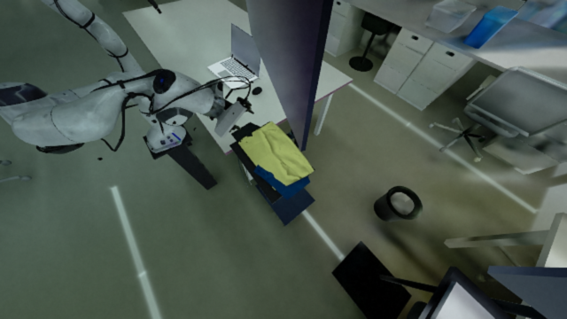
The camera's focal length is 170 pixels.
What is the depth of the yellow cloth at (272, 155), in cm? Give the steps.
True span ≈ 25.5 cm
Edge pixels: (253, 171), (292, 140)
Apparent span = √((292 - 253)² + (171 - 140)²) = 50 px
Distance = focal length · true span / apparent span = 170 · 25.5 / 50 = 86.7 cm
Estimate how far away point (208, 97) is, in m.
0.510
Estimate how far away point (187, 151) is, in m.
1.145
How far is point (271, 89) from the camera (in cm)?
130.9
